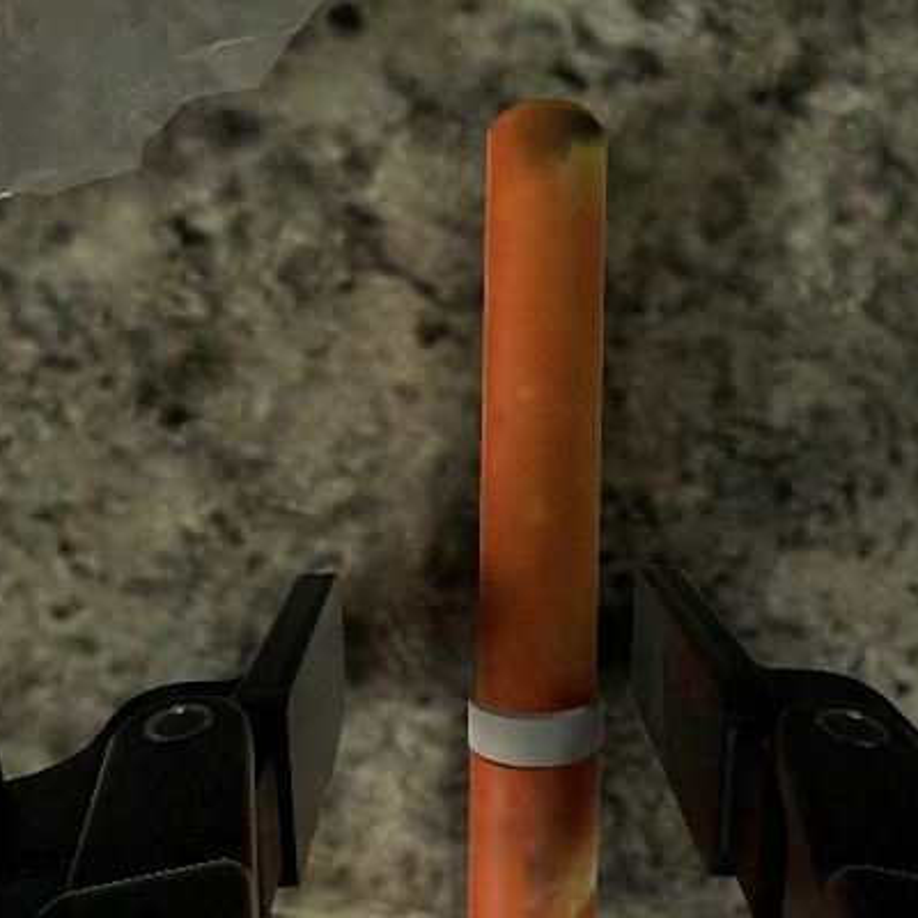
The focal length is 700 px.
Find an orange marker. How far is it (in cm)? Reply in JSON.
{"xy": [517, 650], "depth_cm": 9.3}
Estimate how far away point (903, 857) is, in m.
0.046
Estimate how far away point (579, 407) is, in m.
0.093
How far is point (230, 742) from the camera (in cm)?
5.8
